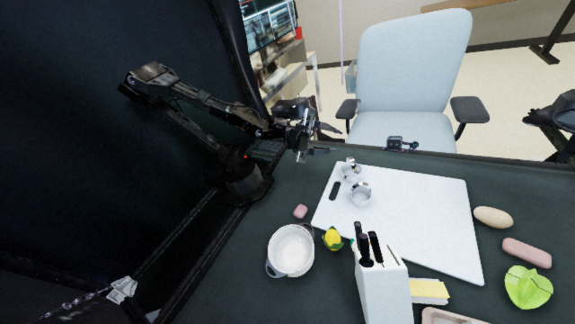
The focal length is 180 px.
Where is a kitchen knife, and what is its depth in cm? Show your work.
Pixel: (375, 247)
Endpoints: (371, 230), (380, 264)
Span in pixels = sqrt((380 - 371)^2 + (264 - 230)^2) = 35 px
True span ≈ 5.8 cm
Distance = focal length * true span / span in pixels = 180 * 5.8 / 35 = 29.8 cm
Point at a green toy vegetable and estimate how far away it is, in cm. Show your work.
Pixel: (518, 288)
Endpoints: (512, 301), (538, 274)
Span in pixels = sqrt((538 - 512)^2 + (301 - 274)^2) = 37 px
True span ≈ 6.8 cm
Distance = focal length * true span / span in pixels = 180 * 6.8 / 37 = 33.1 cm
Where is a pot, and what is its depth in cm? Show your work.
Pixel: (289, 252)
Endpoints: (267, 250), (314, 250)
Span in pixels = 314 - 267 = 47 px
True span ≈ 12.0 cm
Distance = focal length * true span / span in pixels = 180 * 12.0 / 47 = 46.0 cm
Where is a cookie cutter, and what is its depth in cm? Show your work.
Pixel: (350, 180)
Endpoints: (351, 156), (351, 183)
Span in pixels = 183 - 156 = 27 px
True span ≈ 8.8 cm
Distance = focal length * true span / span in pixels = 180 * 8.8 / 27 = 58.7 cm
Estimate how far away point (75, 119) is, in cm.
38.0
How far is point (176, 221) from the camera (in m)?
0.612
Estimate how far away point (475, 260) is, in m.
0.366
